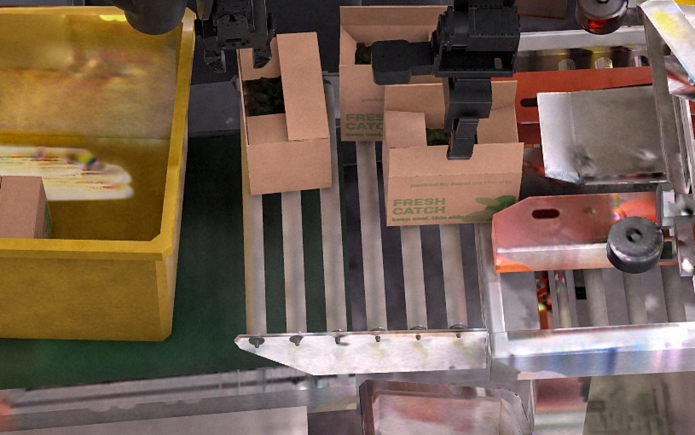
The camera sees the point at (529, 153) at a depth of 317 cm.
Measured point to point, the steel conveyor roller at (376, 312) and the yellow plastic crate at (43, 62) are 62 cm apart.
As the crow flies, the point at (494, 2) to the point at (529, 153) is 47 cm.
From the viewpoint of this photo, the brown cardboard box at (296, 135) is 304 cm away.
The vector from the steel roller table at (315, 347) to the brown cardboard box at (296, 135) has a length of 28 cm.
